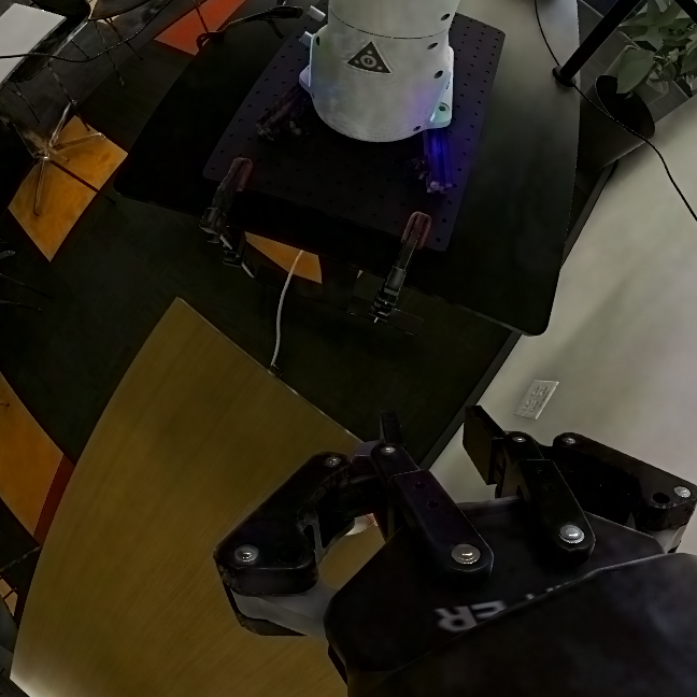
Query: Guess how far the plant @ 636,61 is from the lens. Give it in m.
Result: 0.785
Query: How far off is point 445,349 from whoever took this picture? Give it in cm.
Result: 132.8
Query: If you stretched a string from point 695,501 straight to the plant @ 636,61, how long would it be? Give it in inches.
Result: 68.0
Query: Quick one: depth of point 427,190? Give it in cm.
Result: 38.3
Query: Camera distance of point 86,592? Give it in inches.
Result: 20.3
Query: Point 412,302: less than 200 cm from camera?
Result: Yes.
